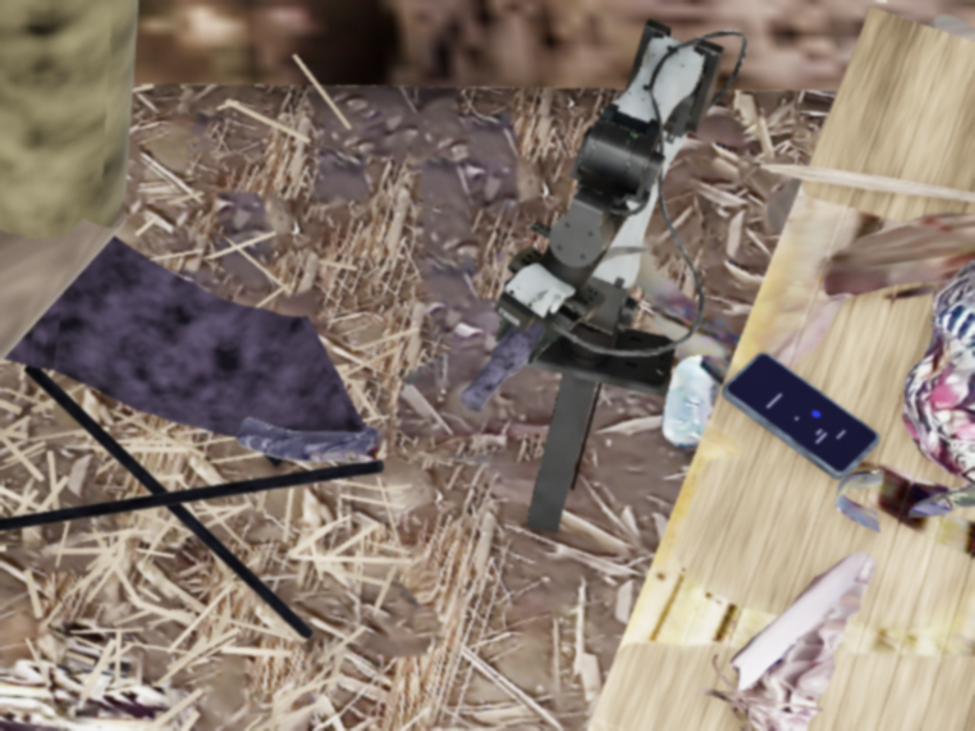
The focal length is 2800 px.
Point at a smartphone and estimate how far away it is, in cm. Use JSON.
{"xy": [835, 451], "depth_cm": 302.3}
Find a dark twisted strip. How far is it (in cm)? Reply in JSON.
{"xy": [856, 512], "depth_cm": 295.9}
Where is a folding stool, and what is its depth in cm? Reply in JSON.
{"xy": [214, 347], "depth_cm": 332.8}
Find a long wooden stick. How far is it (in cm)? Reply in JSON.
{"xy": [869, 181], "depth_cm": 327.8}
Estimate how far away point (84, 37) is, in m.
2.516
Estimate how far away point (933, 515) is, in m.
2.891
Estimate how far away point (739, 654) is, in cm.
280.3
